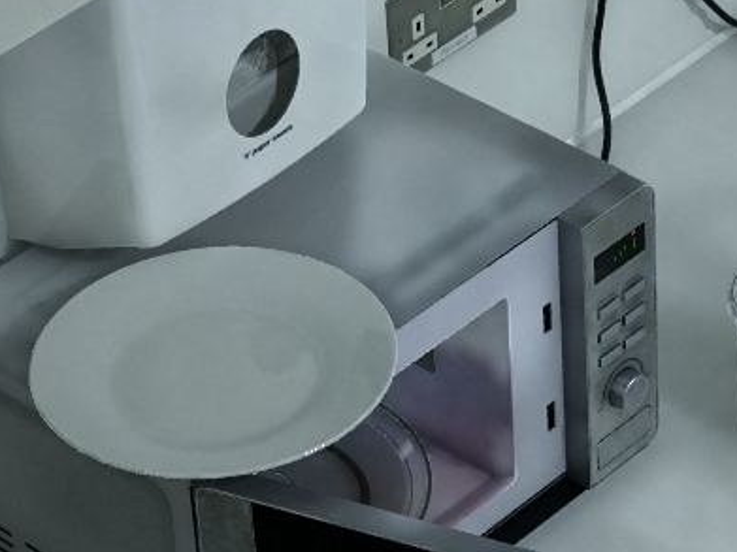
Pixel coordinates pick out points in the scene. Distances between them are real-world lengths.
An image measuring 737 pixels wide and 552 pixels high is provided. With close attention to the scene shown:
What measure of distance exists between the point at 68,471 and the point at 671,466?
0.50 meters

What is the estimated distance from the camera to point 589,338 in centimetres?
273.3

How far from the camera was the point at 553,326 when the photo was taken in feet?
8.97

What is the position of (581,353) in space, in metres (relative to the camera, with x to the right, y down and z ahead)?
(0.152, 0.055, 2.741)

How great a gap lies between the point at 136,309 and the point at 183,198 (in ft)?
0.28

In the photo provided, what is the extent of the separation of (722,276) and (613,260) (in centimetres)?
33.6

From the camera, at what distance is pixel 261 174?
2673 mm

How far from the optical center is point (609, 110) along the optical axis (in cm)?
321.7

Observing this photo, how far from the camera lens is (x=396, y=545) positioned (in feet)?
7.96

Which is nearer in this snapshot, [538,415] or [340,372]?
[340,372]

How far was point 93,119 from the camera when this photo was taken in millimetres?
2574

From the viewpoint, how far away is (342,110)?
2.72 meters

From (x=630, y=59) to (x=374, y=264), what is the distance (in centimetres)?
62.7

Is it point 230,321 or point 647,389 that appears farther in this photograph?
point 647,389

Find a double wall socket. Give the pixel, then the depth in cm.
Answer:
[430,6], 296.9 cm

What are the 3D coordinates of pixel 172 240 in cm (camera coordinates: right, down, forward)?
(-13.7, -2.5, 268.5)

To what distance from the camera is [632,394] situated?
2.78 metres

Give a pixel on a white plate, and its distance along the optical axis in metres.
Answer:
(321, 351), 2.561 metres
